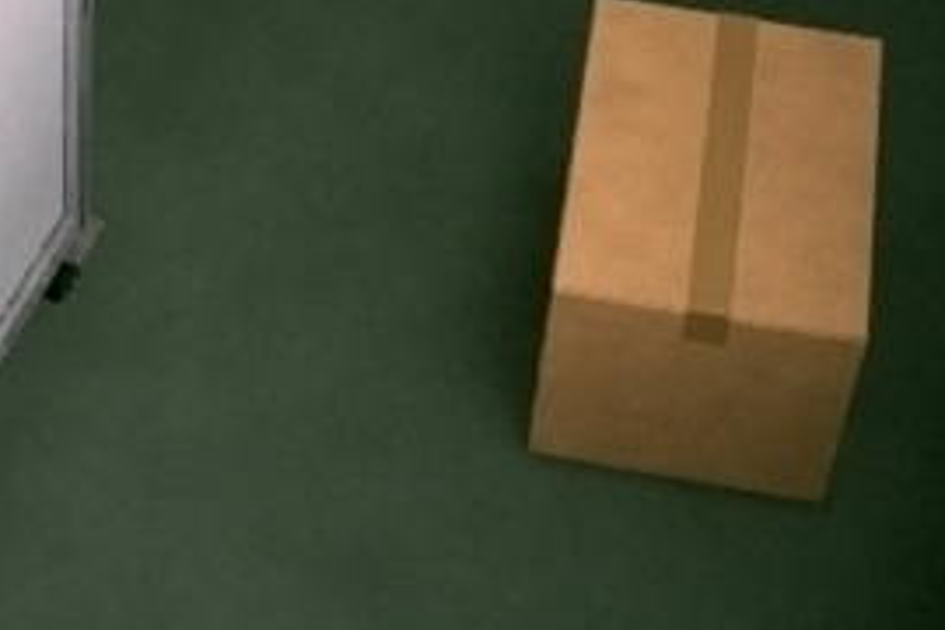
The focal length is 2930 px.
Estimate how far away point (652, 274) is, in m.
3.193
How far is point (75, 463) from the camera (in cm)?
335.9
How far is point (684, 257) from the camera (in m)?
3.212
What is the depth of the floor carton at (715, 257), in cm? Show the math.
True span ≈ 54.5 cm
Endpoints: (682, 478), (753, 17)
Span in the image = √((753 − 682)² + (478 − 17)²) = 466 px
Depth = focal length × true span / span in the image = 2930 × 54.5 / 466 = 342.7 cm
